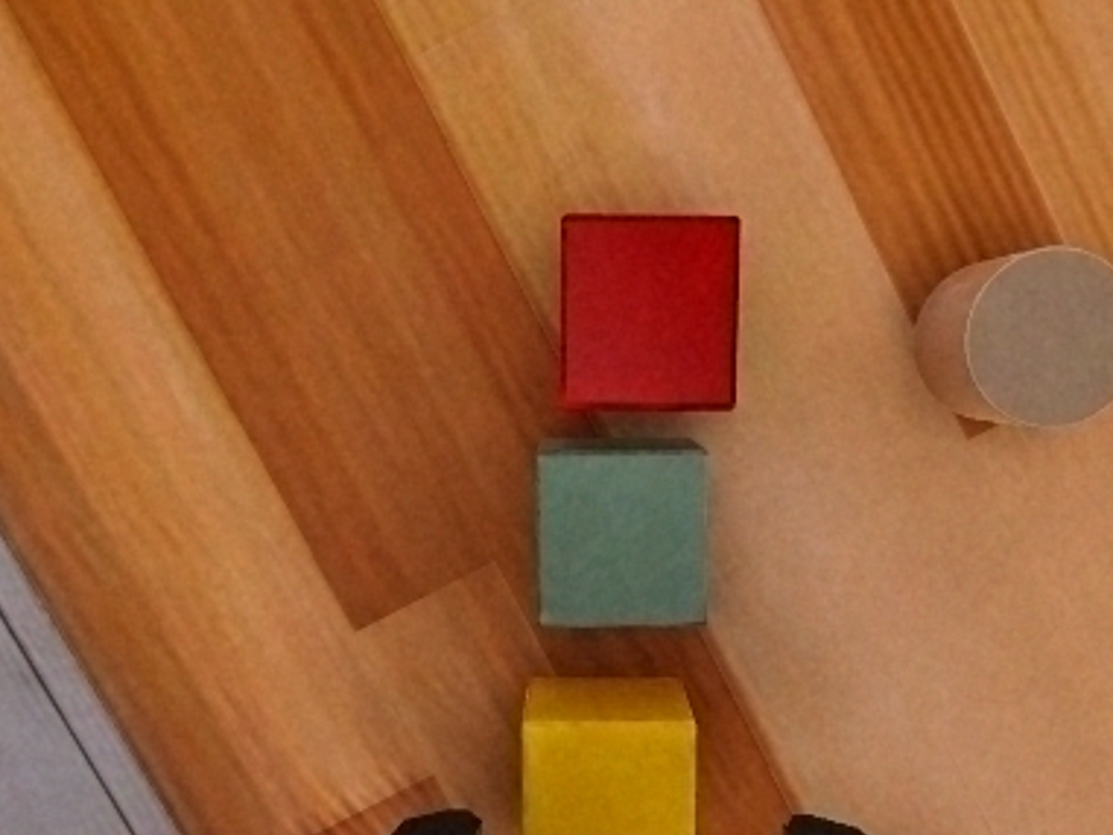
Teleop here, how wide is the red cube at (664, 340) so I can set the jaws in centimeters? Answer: 2.8 centimetres
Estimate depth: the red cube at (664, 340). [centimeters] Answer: 18.8 centimetres
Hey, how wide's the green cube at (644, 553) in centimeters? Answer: 2.8 centimetres
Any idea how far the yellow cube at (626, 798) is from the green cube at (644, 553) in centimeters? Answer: 4.2 centimetres
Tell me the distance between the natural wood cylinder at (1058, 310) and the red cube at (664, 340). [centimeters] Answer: 6.3 centimetres
